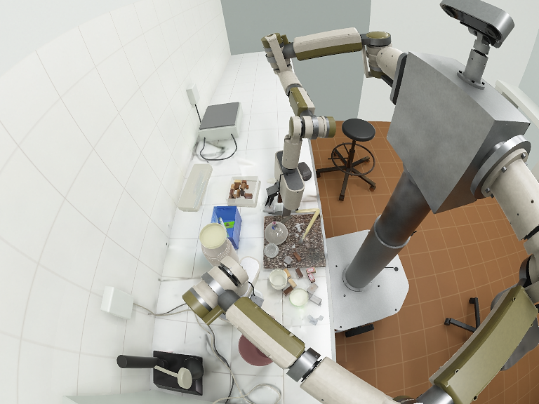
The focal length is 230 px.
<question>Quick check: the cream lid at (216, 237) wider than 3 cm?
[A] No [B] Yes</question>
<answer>[B] Yes</answer>
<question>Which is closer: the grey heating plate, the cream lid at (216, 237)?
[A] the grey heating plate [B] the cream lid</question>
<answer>[B] the cream lid</answer>
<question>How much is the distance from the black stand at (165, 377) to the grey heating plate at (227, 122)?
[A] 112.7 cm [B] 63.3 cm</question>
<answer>[A] 112.7 cm</answer>
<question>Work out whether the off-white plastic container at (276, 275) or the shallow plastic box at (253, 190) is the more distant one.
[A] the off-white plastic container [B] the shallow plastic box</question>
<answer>[B] the shallow plastic box</answer>
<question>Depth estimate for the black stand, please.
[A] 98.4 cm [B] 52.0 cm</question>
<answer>[B] 52.0 cm</answer>
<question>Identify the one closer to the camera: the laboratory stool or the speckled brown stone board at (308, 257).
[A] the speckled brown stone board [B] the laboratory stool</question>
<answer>[A] the speckled brown stone board</answer>
